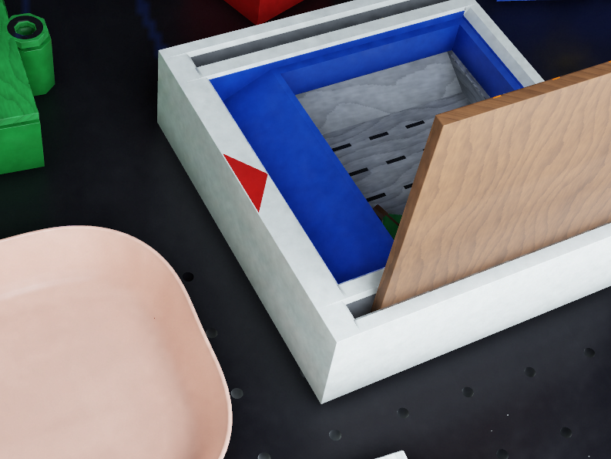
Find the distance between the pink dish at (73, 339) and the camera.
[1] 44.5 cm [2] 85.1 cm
[1] 44.5 cm
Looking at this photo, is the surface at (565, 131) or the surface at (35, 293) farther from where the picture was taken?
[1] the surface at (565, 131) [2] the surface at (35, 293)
[2] the surface at (35, 293)
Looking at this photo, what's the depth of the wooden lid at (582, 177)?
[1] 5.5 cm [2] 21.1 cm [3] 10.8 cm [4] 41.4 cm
[4] 41.4 cm
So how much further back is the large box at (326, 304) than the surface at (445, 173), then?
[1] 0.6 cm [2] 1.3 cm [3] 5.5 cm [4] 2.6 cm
[3] 5.5 cm
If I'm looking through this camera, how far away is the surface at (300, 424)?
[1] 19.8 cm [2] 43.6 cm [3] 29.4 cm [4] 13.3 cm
[2] 43.6 cm
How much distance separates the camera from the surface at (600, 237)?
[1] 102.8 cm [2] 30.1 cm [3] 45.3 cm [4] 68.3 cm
[3] 45.3 cm
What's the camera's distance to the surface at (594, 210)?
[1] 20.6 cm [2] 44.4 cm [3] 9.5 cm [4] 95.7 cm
[2] 44.4 cm
